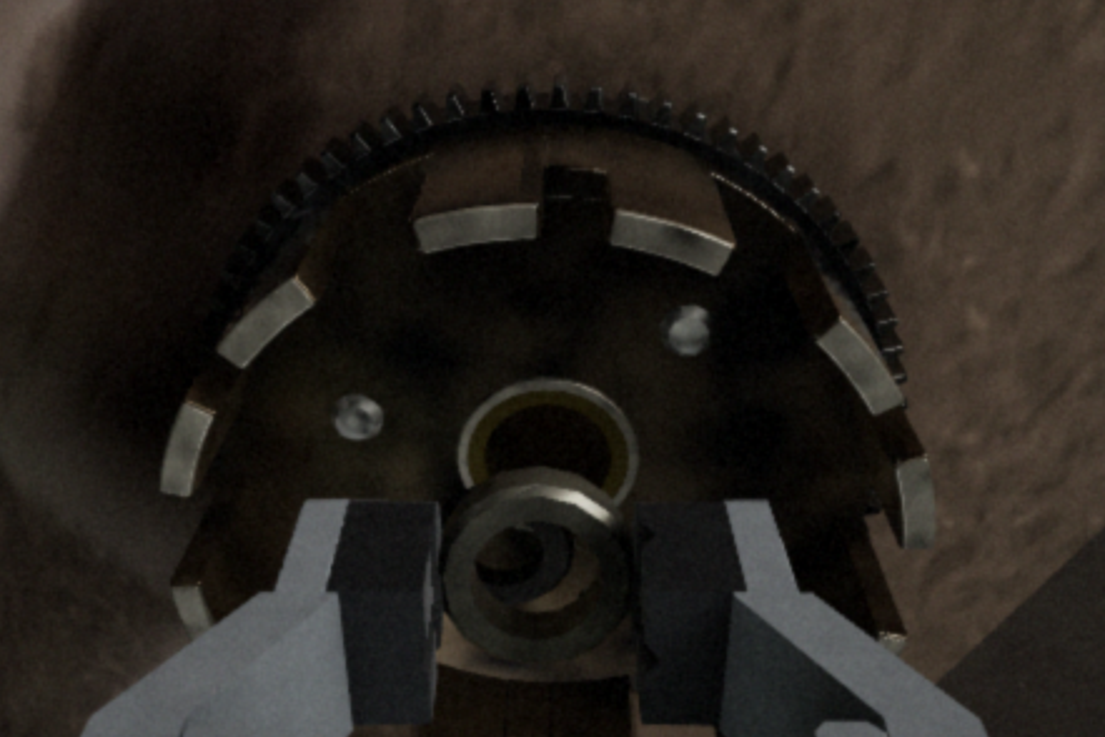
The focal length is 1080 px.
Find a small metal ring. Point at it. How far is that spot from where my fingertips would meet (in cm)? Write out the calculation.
Where the fingertips would meet: at (536, 541), depth ≈ 12.4 cm
Small metal ring: at (555, 627), depth ≈ 12.5 cm
Forward = object depth − fingertip depth = 12.5 − 12.4 = 0.1 cm
Right of the fingertips ≈ 0.2 cm
Down from the fingertips ≈ 1.0 cm
Total distance = √(forward² + right² + down²) = √(0.1² + 0.2² + 1.0²) = 1.0 cm
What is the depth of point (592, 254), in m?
0.158
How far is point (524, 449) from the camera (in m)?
0.192
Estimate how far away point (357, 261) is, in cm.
15.9
